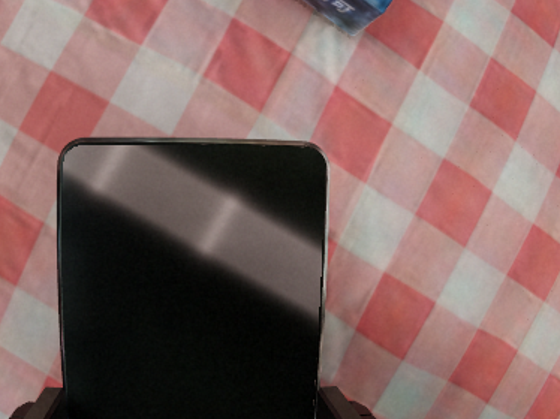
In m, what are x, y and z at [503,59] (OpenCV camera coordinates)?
(0.114, -0.076, 0.235)

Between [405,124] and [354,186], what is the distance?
3.8 centimetres

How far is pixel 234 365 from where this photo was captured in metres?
0.133

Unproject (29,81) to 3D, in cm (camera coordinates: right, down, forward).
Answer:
(-10.7, -5.7, 19.7)

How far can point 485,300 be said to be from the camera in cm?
23.7

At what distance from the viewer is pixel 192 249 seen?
130 millimetres

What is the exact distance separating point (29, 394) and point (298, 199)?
0.160 m

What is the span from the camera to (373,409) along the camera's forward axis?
0.752 feet

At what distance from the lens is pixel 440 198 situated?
0.758 ft

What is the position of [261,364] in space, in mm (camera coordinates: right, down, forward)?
(-5, 42, 134)

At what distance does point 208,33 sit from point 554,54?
0.595 feet

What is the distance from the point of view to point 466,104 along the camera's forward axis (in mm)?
232

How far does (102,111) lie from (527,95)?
205 millimetres

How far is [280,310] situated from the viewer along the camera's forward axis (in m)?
0.135

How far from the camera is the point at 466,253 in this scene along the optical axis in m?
0.234

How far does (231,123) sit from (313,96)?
0.038 meters

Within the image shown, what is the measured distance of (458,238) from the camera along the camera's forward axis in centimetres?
23.3

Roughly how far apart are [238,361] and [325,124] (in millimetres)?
121
